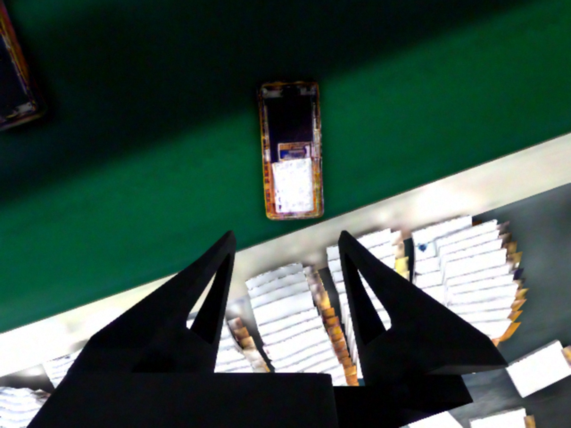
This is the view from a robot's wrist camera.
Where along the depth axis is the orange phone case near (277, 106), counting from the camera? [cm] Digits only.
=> 15.4
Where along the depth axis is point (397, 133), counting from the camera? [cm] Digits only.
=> 16.3
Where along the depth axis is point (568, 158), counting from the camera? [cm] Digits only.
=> 15.9
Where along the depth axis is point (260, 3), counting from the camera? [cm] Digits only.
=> 15.3
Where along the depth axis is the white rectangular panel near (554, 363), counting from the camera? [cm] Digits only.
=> 17.7
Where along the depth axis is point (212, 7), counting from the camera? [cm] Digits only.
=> 15.3
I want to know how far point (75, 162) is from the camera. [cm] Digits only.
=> 16.8
